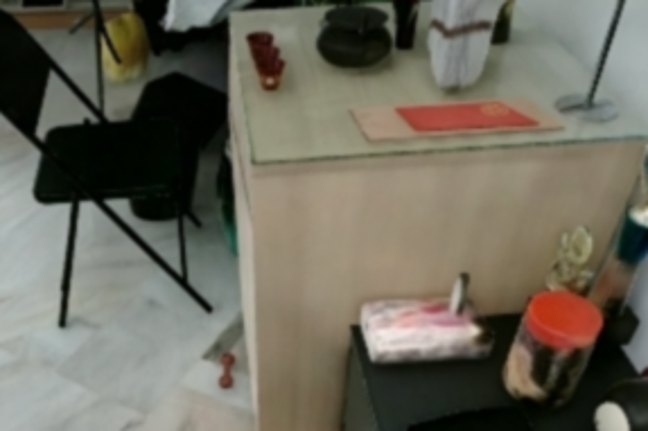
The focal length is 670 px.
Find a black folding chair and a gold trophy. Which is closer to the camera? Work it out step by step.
Black folding chair: at (129, 145), depth ≈ 191.0 cm
Gold trophy: at (570, 265), depth ≈ 101.1 cm
Comparison: 101.1 < 191.0
Closer to the camera: gold trophy
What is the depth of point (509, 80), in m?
1.102
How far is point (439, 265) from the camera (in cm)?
109.4
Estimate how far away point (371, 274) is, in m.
1.096
